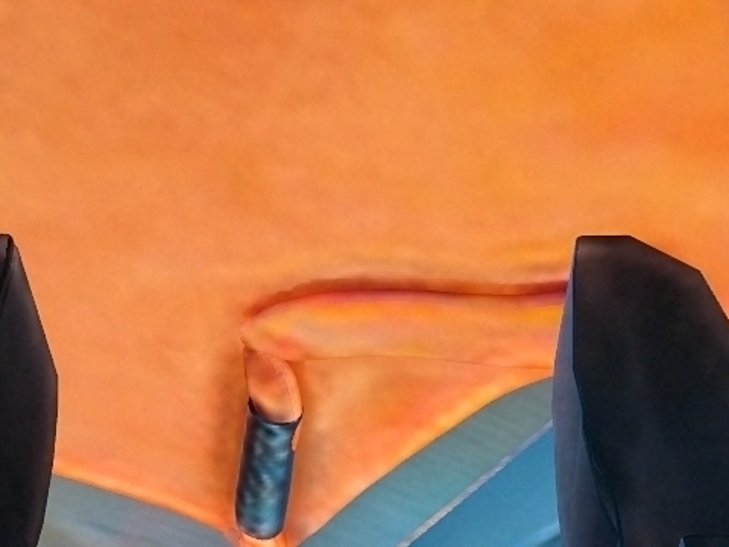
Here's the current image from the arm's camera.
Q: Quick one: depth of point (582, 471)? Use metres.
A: 0.095 m.
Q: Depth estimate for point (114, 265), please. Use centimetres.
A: 24.1 cm.
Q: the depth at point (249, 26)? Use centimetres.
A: 19.7 cm.
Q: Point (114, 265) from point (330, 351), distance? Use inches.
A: 1.9 in.
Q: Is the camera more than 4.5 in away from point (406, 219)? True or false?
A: True.
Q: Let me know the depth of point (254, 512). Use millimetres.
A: 282 mm.
